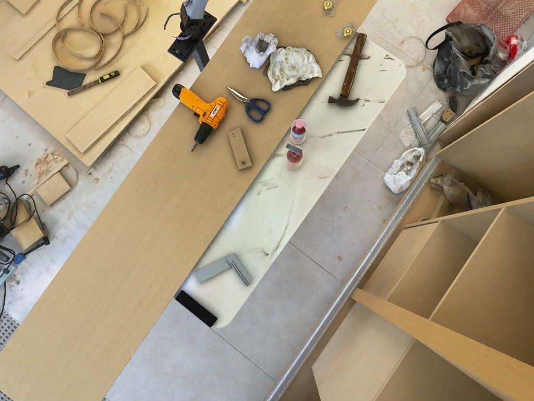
1. Whats the length of the narrow board @ (x=143, y=82)
Roughly is fine.
Approx. 0.5 meters.
2. Judging by the image, how wide do you think the white rag @ (x=295, y=59) is? Roughly is fine.
Approx. 0.2 meters.
3. Between the grey tool bag @ (x=454, y=70) and the white rag @ (x=295, y=59), which is nearer the lens?
The white rag.
4. What is the depth value of the dark sheet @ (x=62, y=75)? Roughly is fine.
Approx. 2.4 meters.
5. How far does the narrow board @ (x=143, y=82) lie from the point of view of this shot? Roughly is fine.
Approx. 2.4 meters.
